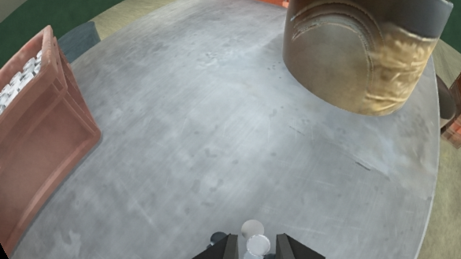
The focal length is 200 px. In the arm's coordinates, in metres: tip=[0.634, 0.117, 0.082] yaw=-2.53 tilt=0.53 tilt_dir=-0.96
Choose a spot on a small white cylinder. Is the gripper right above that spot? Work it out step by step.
Small white cylinder: pixel (262, 248)
Going straight down, the gripper lands at: (256, 250)
Error right in the picture ≈ 0.005 m
Error up in the picture ≈ 0.002 m
Picture right, in the arm's axes = (cos(yaw), sin(yaw)) = (cos(-2.53), sin(-2.53)) = (-0.819, -0.574)
Picture up, in the arm's axes = (-sin(yaw), cos(yaw)) = (0.574, -0.819)
Move = error right × picture right + error up × picture up = 0.005 × (-0.819, -0.574) + 0.002 × (0.574, -0.819) = (-0.003, -0.005) m
New position = tip + move = (0.634, 0.117) + (-0.003, -0.005) = (0.631, 0.112) m
Length of the move = √((-0.003)² + (-0.005)²) = 0.006 m
Lined up (within 0.02 m)? 0.006 < 0.02, so yes
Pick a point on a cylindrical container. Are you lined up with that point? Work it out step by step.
Cylindrical container: pixel (351, 19)
Going straight down, the gripper lands at: (256, 250)
Error right in the picture ≈ 0.085 m
Error up in the picture ≈ 0.164 m
Picture right, in the arm's axes = (cos(yaw), sin(yaw)) = (cos(-2.53), sin(-2.53)) = (-0.819, -0.574)
Picture up, in the arm's axes = (-sin(yaw), cos(yaw)) = (0.574, -0.819)
Move = error right × picture right + error up × picture up = 0.085 × (-0.819, -0.574) + 0.164 × (0.574, -0.819) = (0.025, -0.183) m
New position = tip + move = (0.634, 0.117) + (0.025, -0.183) = (0.659, -0.066) m
Length of the move = √(0.025² + (-0.183)²) = 0.185 m
Lined up (within 0.02 m)? 0.185 ≥ 0.02, so no
